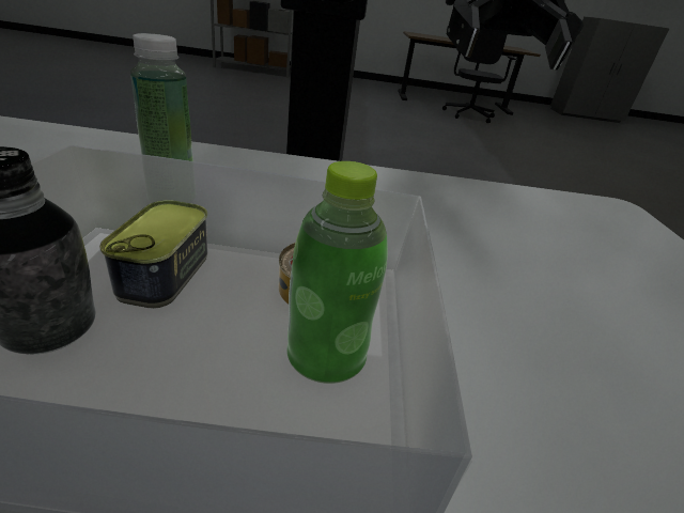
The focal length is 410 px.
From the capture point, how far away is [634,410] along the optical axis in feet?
1.042

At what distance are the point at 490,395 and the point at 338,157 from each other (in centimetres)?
92.2

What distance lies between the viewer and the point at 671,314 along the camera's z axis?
435 millimetres

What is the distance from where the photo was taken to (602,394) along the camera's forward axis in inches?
12.90

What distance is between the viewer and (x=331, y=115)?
108.0 centimetres

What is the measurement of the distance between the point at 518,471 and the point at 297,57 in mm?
1002

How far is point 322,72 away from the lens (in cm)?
102.6

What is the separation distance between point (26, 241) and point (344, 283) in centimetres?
19.1

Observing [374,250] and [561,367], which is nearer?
[374,250]

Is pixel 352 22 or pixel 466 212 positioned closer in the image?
pixel 466 212

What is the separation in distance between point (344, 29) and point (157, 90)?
690 mm

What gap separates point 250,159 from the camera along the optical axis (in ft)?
2.167

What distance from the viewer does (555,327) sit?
39.3 centimetres

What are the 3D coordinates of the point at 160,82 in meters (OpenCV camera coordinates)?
(-0.182, -0.175, 0.417)

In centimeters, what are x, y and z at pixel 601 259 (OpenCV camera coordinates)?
(32.7, 0.3, 52.1)

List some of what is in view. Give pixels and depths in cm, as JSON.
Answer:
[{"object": "green bottle", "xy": [332, 352], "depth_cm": 27.8}, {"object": "black-capped bottle", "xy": [42, 253], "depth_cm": 25.1}, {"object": "rectangular can", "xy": [173, 235], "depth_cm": 35.3}]

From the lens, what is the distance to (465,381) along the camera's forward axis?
1.058 feet

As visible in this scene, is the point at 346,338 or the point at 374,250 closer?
the point at 374,250
